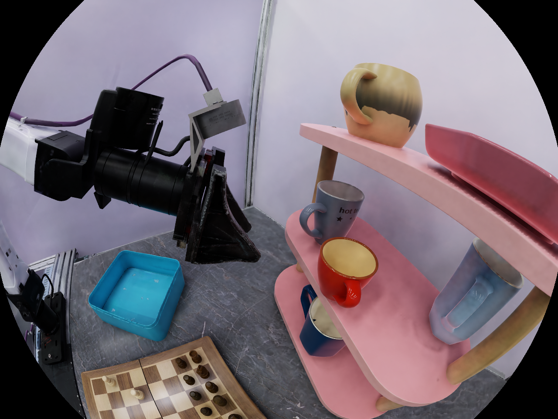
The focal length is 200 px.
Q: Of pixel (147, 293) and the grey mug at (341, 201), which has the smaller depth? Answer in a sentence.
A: The grey mug at (341, 201) is closest.
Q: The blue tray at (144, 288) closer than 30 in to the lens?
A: Yes.
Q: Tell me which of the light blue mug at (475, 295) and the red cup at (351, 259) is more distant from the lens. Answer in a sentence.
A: The red cup is deeper.
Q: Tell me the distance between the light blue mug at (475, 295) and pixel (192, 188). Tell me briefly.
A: roughly 10.3 in
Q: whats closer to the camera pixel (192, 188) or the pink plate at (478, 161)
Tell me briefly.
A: The pink plate at (478, 161).
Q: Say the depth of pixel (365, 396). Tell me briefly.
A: Roughly 7.8 in.
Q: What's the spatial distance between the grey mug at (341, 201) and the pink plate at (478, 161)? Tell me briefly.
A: About 7.1 in apart.
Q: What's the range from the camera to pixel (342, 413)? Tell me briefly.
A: Around 6.9 in.
